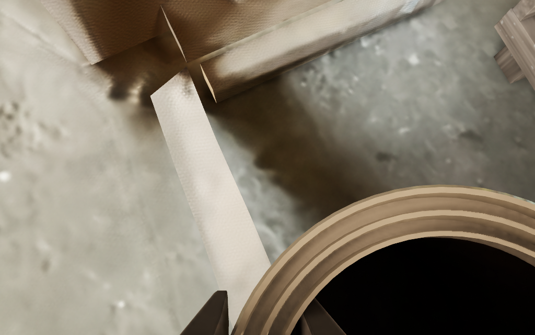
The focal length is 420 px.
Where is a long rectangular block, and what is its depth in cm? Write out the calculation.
Position in the image: (247, 262)
Opposite edges: (189, 205), (237, 187)
Size in the image = sqrt((237 - 189)^2 + (205 - 187)^2) = 51 px
True size: about 4.8 cm
Distance = focal length * true size / size in the image = 420 * 4.8 / 51 = 39.5 cm
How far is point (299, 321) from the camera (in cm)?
10.4
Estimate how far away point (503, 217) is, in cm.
9.6
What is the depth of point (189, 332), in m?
0.082
